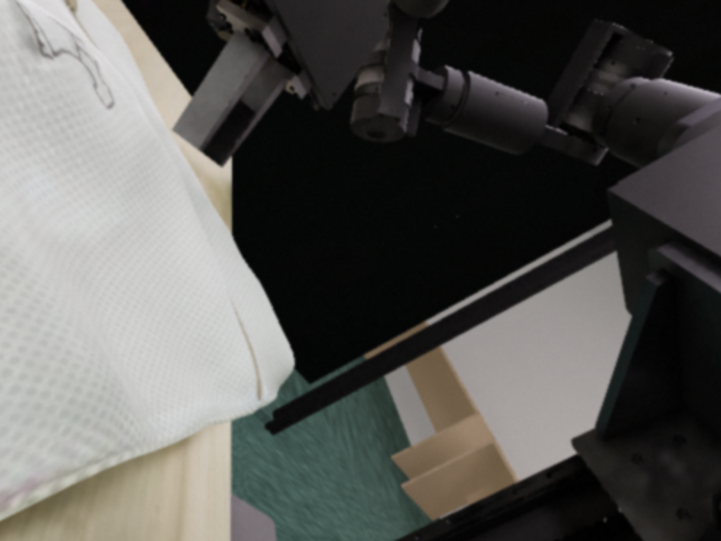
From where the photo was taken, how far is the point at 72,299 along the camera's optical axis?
155mm

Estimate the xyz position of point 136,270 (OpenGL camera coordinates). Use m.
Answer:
(-0.116, 0.000, -0.225)

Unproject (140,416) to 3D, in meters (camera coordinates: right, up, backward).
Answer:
(-0.082, -0.054, -0.161)

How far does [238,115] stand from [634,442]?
474 millimetres

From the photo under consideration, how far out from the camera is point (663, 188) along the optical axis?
0.381 meters

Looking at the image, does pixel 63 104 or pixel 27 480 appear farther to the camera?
pixel 63 104

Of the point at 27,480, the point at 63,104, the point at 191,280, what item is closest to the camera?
the point at 27,480

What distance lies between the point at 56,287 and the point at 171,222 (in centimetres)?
11.9

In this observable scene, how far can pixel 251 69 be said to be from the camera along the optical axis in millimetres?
276

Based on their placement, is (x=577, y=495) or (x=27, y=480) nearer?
(x=27, y=480)

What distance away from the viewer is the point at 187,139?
0.282 m

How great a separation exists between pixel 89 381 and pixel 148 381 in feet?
0.203

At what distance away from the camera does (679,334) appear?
1.309 feet

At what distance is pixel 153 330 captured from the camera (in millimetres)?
218

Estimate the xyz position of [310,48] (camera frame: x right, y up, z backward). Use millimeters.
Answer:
(-35, 146, -298)

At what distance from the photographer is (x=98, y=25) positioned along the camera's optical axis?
0.368 metres

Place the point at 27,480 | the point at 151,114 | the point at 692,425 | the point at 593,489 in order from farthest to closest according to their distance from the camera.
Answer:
the point at 593,489 → the point at 692,425 → the point at 151,114 → the point at 27,480

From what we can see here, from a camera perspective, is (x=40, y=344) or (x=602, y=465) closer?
(x=40, y=344)

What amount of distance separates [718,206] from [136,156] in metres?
0.393

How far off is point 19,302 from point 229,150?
0.666 ft

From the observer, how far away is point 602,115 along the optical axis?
1.900 feet

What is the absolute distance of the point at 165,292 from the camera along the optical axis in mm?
240

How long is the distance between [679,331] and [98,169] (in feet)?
1.446
